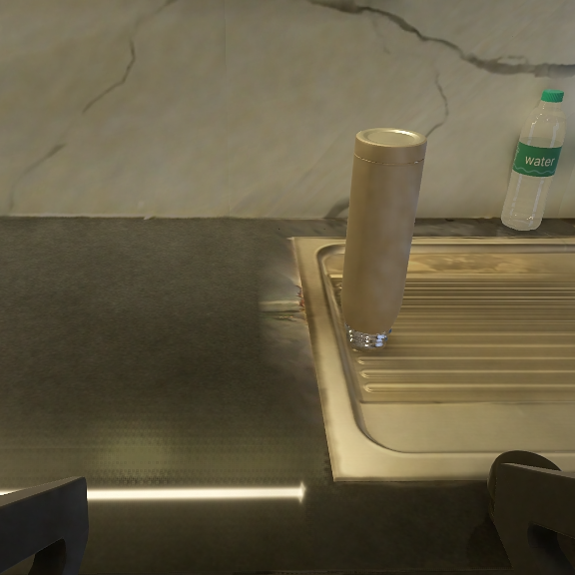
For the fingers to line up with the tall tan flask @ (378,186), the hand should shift 11 cm to the right.
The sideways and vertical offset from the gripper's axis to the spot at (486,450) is 20 cm to the right and 16 cm down.
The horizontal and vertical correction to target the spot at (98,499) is 13 cm to the left and 17 cm down.
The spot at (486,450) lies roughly 44 cm from the fingertips.
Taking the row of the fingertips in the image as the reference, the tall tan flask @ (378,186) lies above it.
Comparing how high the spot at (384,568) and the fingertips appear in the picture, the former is lower.
